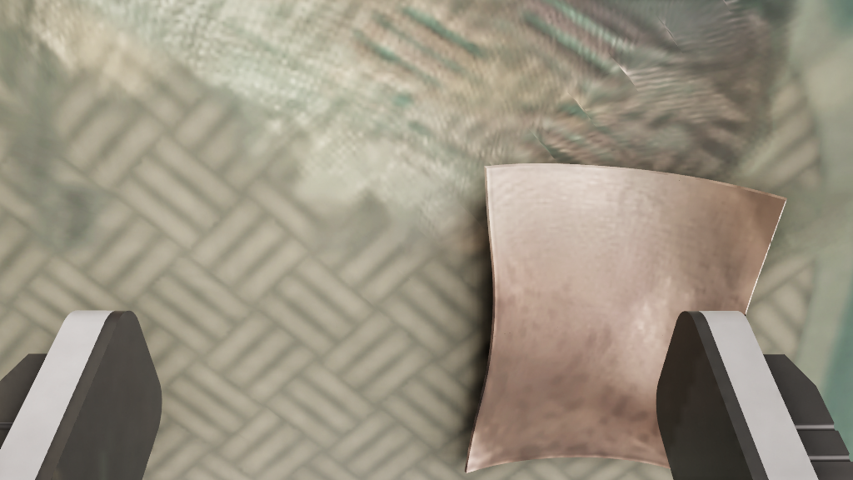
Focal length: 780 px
The horizontal offset in the image from the tool tip to point (x=294, y=171) is 0.8 inches left.
The arm's lateral step to align the jaws with point (x=126, y=202) is 2.0 inches left.
The gap from the gripper tips to point (x=437, y=54) is around 2.0 inches.
